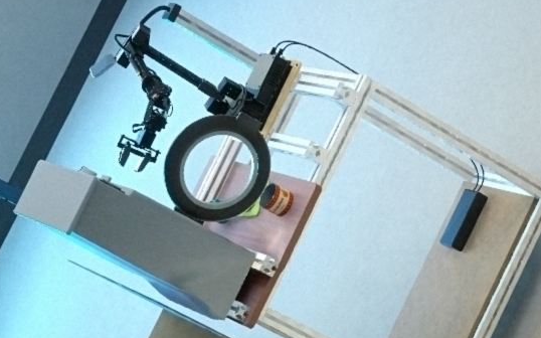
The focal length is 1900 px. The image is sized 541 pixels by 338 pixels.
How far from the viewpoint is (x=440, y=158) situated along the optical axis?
5.000 meters

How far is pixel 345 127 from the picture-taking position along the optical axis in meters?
4.479

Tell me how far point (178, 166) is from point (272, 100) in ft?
1.425

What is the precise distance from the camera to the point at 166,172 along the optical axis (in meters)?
4.297

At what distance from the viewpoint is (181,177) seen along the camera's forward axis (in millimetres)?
4312

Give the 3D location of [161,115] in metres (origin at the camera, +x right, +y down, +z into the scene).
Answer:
(-0.247, -0.122, 4.314)

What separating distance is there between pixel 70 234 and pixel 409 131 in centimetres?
110.5

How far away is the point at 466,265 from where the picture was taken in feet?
15.975

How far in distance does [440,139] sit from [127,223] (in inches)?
33.37

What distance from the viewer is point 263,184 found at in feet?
14.359

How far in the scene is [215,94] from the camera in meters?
4.614

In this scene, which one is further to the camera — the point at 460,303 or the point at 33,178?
the point at 460,303

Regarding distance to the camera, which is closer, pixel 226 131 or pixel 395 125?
pixel 226 131

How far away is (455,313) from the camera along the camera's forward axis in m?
4.811

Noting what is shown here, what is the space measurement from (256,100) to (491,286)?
74.8 cm

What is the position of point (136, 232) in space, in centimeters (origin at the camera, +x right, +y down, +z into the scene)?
(-30.0, 14.3, 425.6)

